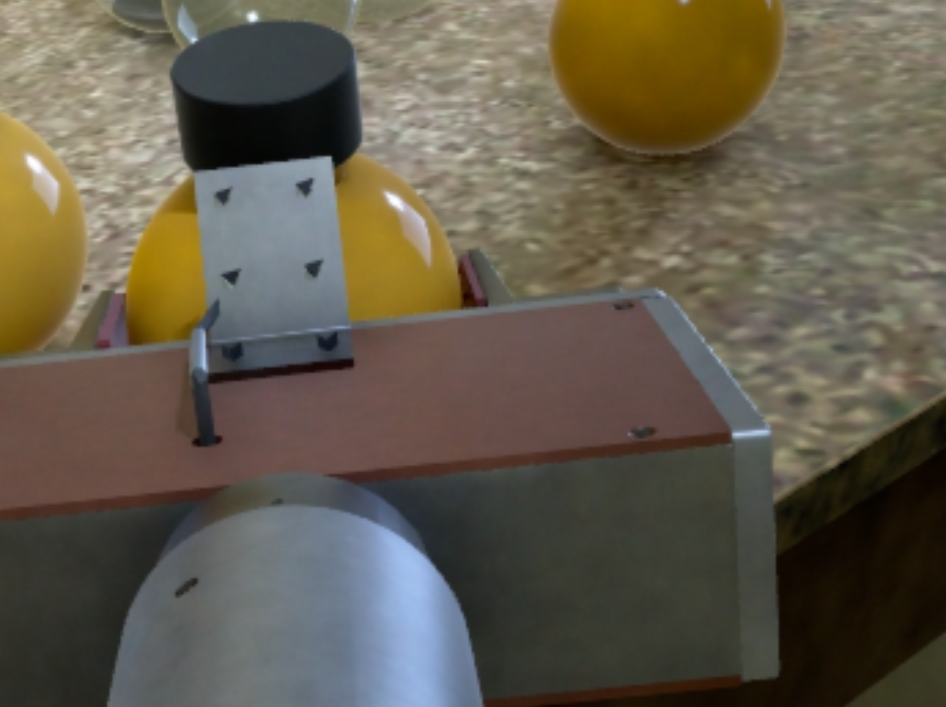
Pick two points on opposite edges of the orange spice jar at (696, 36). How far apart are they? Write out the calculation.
Physical size ≈ 8.0 cm
Endpoints: (548, 36), (786, 36)
Size in pixels = 786 - 548 = 238 px
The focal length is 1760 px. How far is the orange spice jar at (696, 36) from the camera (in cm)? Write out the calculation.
Distance = focal length × physical size / size in pixels = 1760 × 8.0 / 238 = 59.2 cm
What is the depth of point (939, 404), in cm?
47.2
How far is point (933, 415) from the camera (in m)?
0.47
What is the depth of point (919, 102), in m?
0.64
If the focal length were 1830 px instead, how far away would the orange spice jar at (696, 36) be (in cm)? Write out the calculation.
Distance = focal length × physical size / size in pixels = 1830 × 8.0 / 238 = 61.5 cm
